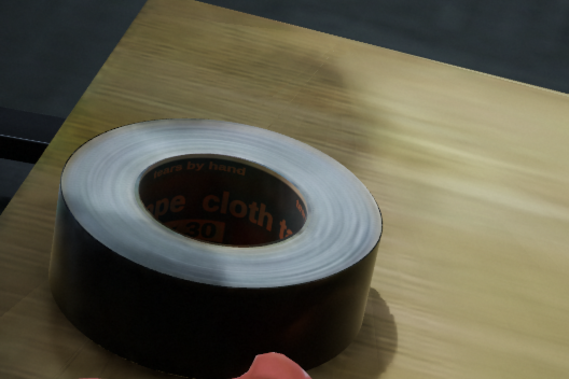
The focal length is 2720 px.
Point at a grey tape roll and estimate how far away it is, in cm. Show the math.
Pixel: (207, 274)
Endpoints: (54, 227), (372, 273)
Size in pixels = √((372 − 54)² + (273 − 227)²) = 321 px
Physical size ≈ 14.2 cm
Distance from the camera = focal length × physical size ÷ size in pixels = 2720 × 14.2 ÷ 321 = 120.3 cm
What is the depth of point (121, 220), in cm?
119.0
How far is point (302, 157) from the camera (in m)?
1.26
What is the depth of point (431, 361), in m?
1.23
